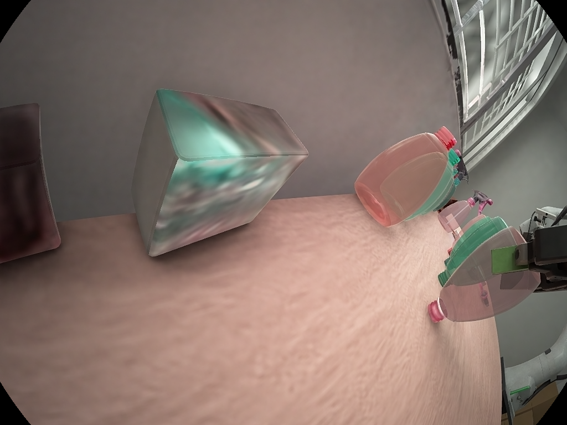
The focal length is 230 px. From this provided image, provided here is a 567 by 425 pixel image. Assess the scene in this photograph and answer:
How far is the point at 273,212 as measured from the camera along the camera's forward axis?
0.496ft

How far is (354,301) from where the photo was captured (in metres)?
0.146

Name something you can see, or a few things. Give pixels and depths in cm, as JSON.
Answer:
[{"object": "small block", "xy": [220, 156], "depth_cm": 6.1}, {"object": "pink spray bottle", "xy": [455, 211], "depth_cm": 59.4}, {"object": "pink empty bottle", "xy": [416, 177], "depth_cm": 20.8}]

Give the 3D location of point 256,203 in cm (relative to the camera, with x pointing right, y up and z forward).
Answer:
(-1.3, 0.4, 11.0)

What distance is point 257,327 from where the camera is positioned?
95mm

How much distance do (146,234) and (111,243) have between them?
0.018 meters

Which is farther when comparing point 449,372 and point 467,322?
point 467,322

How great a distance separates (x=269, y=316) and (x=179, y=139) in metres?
0.087

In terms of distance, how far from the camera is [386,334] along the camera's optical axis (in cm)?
14.4

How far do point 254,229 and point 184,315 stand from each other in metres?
0.065

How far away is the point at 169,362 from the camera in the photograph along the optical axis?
63 mm

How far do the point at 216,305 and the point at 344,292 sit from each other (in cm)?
9.1

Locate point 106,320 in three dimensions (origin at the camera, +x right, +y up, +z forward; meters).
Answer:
(-0.063, -0.039, 0.058)

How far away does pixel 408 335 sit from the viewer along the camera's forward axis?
0.160m

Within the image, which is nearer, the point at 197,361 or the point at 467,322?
the point at 197,361

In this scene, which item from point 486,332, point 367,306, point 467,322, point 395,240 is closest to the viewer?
point 367,306

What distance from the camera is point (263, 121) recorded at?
0.093 m

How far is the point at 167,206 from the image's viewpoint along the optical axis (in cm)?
6.3
